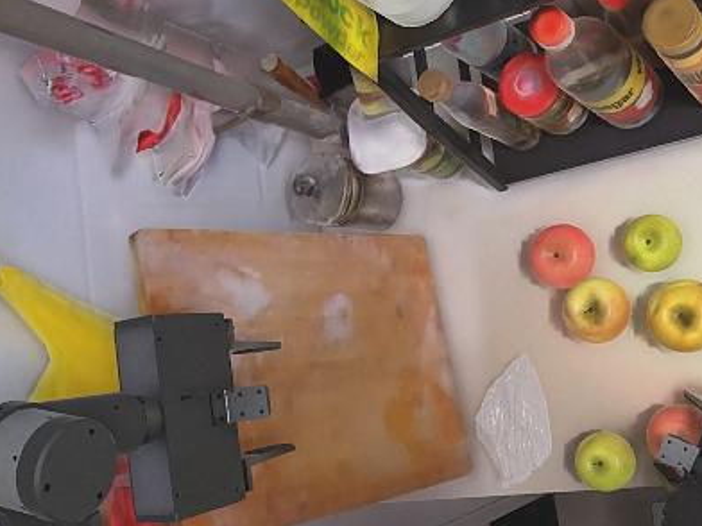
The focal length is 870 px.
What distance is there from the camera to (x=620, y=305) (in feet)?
3.118

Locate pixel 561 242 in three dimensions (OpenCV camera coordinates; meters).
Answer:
(0.240, -0.023, 0.986)

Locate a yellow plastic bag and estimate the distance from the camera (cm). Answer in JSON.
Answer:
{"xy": [92, 337], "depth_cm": 83.3}

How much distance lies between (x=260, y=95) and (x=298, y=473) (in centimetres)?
41.0

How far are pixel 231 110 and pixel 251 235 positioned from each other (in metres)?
0.140

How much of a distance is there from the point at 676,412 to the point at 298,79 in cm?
56.9

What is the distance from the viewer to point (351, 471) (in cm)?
94.0

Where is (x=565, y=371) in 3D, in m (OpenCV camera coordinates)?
(0.259, 0.131, 1.039)

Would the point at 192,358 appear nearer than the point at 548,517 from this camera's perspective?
Yes

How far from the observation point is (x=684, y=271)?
0.972 meters

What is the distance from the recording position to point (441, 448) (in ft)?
3.455

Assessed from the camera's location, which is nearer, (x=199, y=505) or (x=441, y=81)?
(x=199, y=505)

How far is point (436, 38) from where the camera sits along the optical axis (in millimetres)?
766

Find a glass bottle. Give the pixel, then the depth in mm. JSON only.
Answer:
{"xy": [520, 135], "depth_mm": 1008}

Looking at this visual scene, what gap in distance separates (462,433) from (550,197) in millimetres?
315

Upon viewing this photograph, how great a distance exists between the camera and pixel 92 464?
500mm

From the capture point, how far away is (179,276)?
0.854 metres

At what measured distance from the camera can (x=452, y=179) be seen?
44.66 inches
